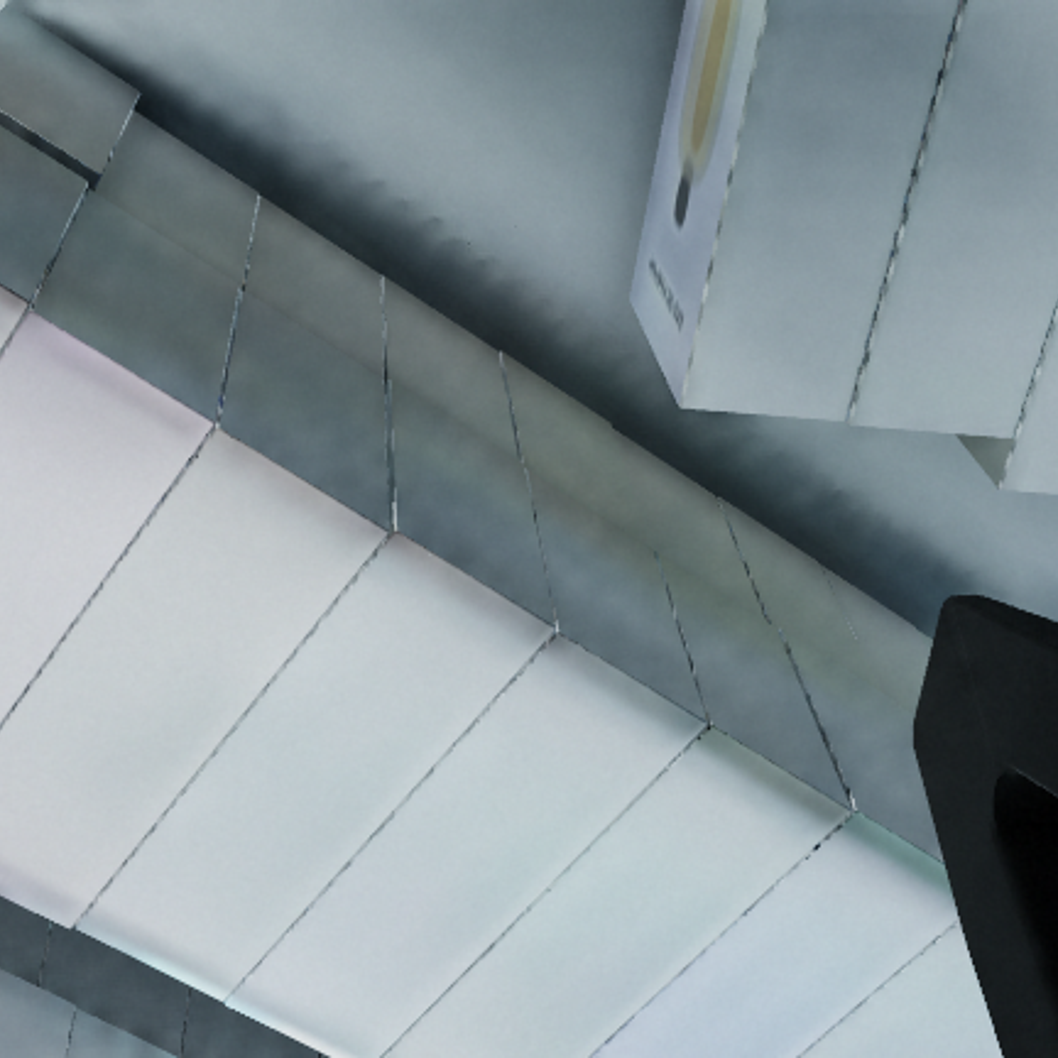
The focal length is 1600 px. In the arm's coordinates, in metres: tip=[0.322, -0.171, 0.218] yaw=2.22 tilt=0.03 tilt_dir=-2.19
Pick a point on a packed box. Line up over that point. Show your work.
Packed box: at (1029, 111)
Spot straight below the gripper: (342, 82)
Error right in the picture ~ 0.104 m
Error up in the picture ~ 0.009 m
Picture right, in the arm's axes = (cos(yaw), sin(yaw)) = (cos(2.22), sin(2.22)) = (-0.605, 0.797)
Picture up, in the arm's axes = (-sin(yaw), cos(yaw)) = (-0.797, -0.605)
Move = error right * picture right + error up * picture up = 0.104 * (-0.605, 0.797) + 0.009 * (-0.797, -0.605) = (-0.070, 0.077) m
Goal = tip + move = (0.322, -0.171) + (-0.070, 0.077) = (0.252, -0.094) m
Length of the move = sqrt((-0.070)**2 + 0.077**2) = 0.104 m
Already lined up (within 0.02 m)? 0.104 >= 0.02, so no
